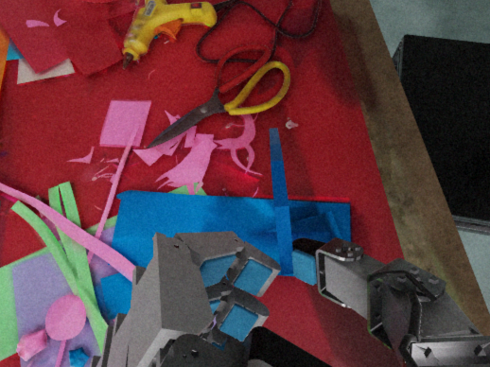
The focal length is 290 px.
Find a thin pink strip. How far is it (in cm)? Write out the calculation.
Position in the image: (105, 217)
Opposite edges: (96, 238), (136, 123)
Apparent span = √((136 − 96)² + (238 − 123)²) = 122 px
Real span ≈ 14.5 cm
Distance = focal length × real span ÷ apparent span = 290 × 14.5 ÷ 122 = 34.5 cm
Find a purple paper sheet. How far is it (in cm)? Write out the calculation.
Position in the image: (46, 277)
Opposite edges: (20, 265), (46, 317)
Apparent span = √((46 − 20)² + (317 − 265)²) = 58 px
Real span ≈ 6.6 cm
Distance = focal length × real span ÷ apparent span = 290 × 6.6 ÷ 58 = 33.0 cm
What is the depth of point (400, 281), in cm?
14.0
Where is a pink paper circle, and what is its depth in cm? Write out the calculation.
Position in the image: (61, 323)
Opposite edges: (65, 296), (65, 339)
Apparent span = 339 − 296 = 43 px
Real span ≈ 4.2 cm
Distance = focal length × real span ÷ apparent span = 290 × 4.2 ÷ 43 = 28.3 cm
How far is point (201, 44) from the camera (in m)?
0.41
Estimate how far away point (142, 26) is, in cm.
39.2
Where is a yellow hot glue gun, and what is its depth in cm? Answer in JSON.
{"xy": [167, 16], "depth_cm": 39.8}
